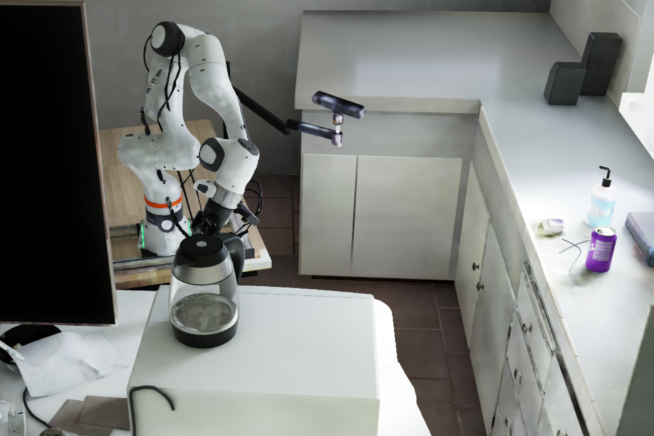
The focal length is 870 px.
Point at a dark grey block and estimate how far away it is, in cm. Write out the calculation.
Position in the image: (608, 53)
Edges: (588, 95), (607, 32)
Size in pixels = sqrt((607 - 588)^2 + (95 - 32)^2) = 66 px
Actual size ≈ 26.0 cm
Depth = focal length * actual size / size in pixels = 870 * 26.0 / 66 = 342.7 cm
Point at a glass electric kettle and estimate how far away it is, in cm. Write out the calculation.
Position in the image: (198, 319)
Edges: (200, 345), (210, 235)
Size in pixels = sqrt((210 - 200)^2 + (345 - 235)^2) = 110 px
Actual size ≈ 24.4 cm
Depth = focal length * actual size / size in pixels = 870 * 24.4 / 110 = 193.0 cm
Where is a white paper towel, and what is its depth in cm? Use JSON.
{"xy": [41, 366], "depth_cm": 228.3}
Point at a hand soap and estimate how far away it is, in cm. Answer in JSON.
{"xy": [606, 202], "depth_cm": 253.5}
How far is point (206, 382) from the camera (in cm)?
183.1
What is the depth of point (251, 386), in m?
1.818
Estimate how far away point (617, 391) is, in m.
1.969
